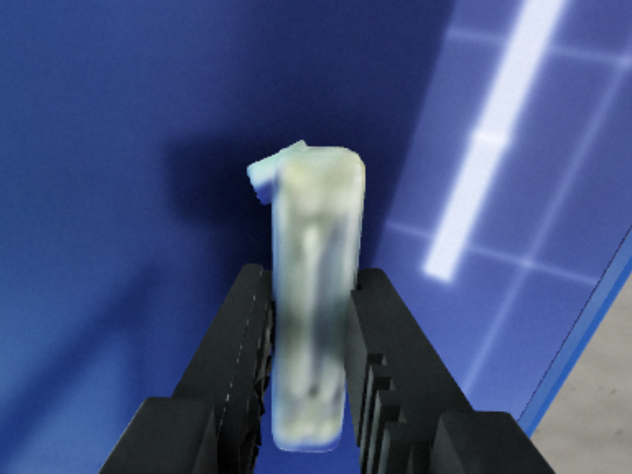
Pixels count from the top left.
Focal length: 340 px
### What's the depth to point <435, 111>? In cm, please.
Point <435, 111> sits about 7.9 cm away.

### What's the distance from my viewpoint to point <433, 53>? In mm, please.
That's 75 mm.

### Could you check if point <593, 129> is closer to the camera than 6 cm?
no

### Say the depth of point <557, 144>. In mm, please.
Depth: 82 mm.

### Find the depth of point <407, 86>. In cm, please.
Close to 7.7 cm.

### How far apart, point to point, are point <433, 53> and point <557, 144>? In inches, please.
It's about 1.4 in.

